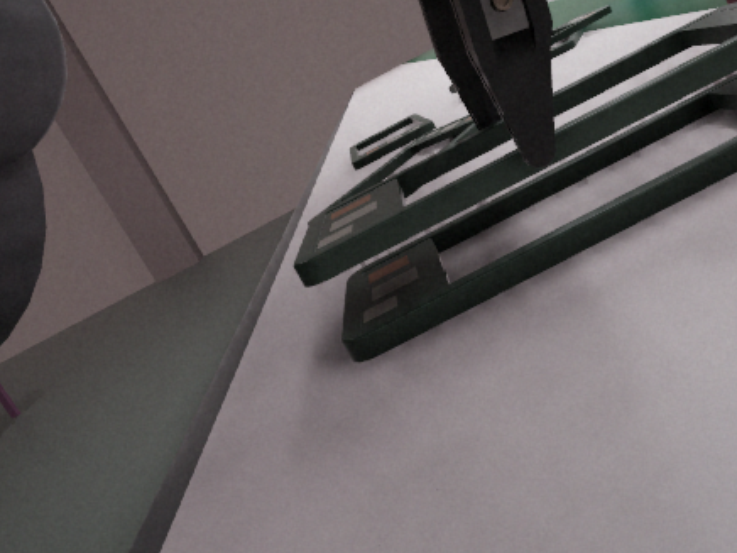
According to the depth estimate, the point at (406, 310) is 8.4 inches from the camera.
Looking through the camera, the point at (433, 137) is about 21.2 inches away.
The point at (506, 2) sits 7.1 inches from the camera.
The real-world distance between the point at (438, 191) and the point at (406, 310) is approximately 1.3 inches.
